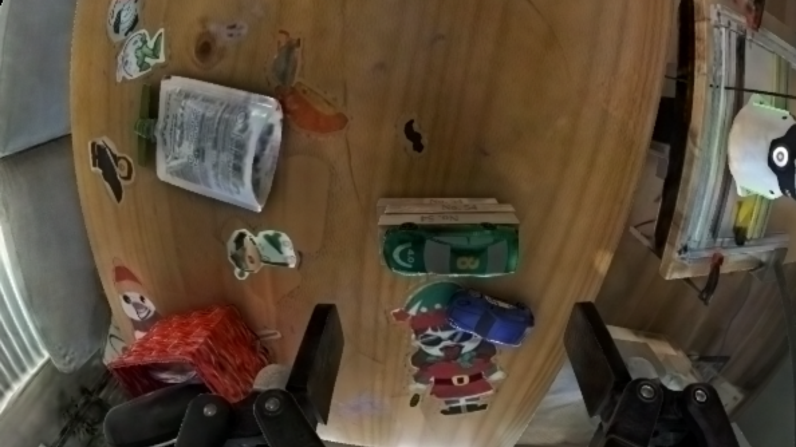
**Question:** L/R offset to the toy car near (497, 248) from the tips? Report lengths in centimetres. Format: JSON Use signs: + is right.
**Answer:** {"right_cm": 2.4}

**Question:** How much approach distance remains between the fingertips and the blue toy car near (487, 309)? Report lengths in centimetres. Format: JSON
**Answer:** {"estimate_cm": 7.4}

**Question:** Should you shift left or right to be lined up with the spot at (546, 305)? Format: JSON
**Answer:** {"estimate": "right"}

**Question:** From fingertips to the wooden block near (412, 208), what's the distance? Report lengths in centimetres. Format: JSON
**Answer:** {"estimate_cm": 8.0}

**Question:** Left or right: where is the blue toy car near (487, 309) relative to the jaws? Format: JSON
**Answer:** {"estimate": "right"}

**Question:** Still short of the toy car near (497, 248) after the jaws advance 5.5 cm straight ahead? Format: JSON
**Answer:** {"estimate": false}

